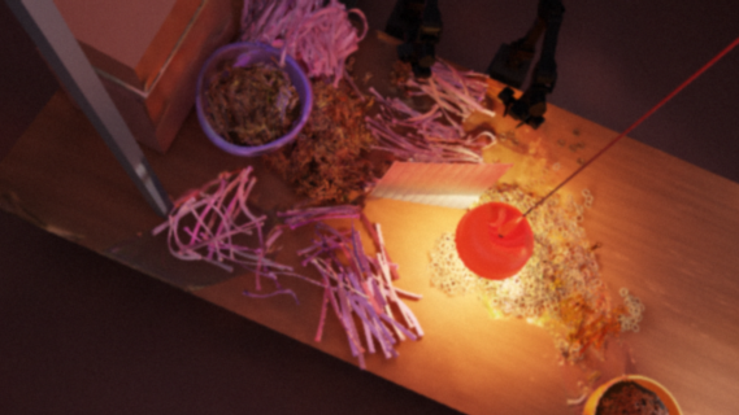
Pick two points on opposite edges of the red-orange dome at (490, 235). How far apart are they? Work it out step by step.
Actual size ≈ 25.7 cm
Edges: (467, 212), (522, 268)
Size in the image = √((522 − 467)² + (268 − 212)²) = 78 px
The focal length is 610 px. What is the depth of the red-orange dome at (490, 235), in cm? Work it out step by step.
Distance = focal length × actual size / size in the image = 610 × 25.7 / 78 = 201.0 cm
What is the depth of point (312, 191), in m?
2.20
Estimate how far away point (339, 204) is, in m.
2.21
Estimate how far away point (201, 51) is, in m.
2.11
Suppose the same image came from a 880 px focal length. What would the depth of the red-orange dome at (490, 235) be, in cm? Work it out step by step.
Distance = focal length × actual size / size in the image = 880 × 25.7 / 78 = 289.9 cm
